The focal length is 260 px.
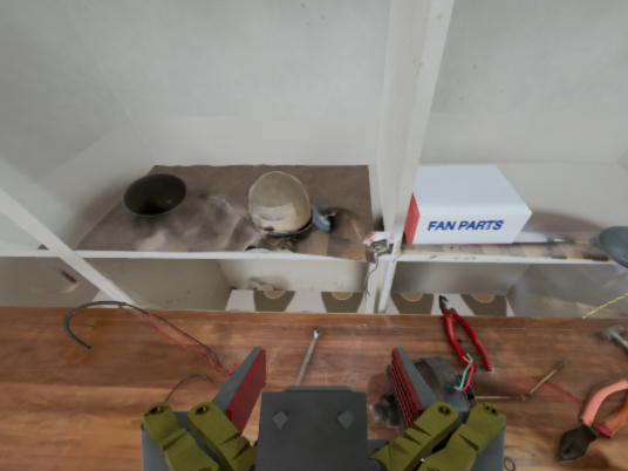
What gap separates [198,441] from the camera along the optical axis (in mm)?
112

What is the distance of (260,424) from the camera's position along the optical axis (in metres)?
0.07

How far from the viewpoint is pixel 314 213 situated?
0.55 metres

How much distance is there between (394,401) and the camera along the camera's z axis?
40.3 centimetres

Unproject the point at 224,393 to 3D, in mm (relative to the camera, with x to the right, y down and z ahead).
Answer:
(-43, 78, 135)

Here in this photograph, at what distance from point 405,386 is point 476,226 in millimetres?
385

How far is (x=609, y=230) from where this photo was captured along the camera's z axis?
15.96 inches

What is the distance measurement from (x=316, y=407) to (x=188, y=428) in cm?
7.9

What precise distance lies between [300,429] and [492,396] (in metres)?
0.57

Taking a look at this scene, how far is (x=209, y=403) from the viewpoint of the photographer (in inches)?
4.75

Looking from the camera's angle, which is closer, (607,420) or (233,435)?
(233,435)

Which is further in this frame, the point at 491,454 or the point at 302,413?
the point at 491,454

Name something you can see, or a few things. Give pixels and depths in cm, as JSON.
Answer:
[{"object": "beige rounded dome", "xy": [272, 192], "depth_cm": 45.0}, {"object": "red handled pliers", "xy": [475, 340], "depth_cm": 51.8}, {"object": "dark round disc", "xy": [158, 197], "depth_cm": 55.6}]

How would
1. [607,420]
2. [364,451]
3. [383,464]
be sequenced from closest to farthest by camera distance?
[364,451]
[383,464]
[607,420]

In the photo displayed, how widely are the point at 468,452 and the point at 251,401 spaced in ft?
0.36

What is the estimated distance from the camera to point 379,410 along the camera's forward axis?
1.334 ft

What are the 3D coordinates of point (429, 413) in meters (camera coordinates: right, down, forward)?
(0.049, 0.075, 0.106)

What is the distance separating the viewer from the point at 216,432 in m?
0.10
